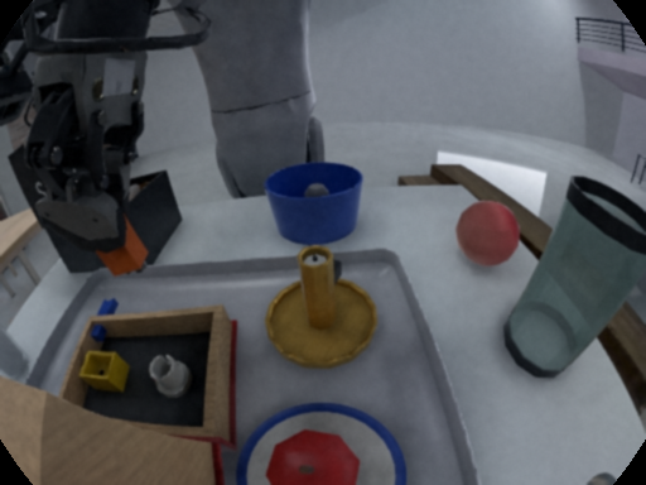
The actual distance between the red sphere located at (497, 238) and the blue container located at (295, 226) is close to 0.222 metres.
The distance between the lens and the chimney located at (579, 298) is 0.104 metres.
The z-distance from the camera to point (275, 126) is 0.423 metres.
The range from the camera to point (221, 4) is 0.263 metres.
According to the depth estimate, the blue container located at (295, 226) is 0.301 metres from the camera.
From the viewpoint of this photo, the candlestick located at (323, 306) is 0.191 metres away.
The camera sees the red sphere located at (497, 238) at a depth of 0.221 metres.
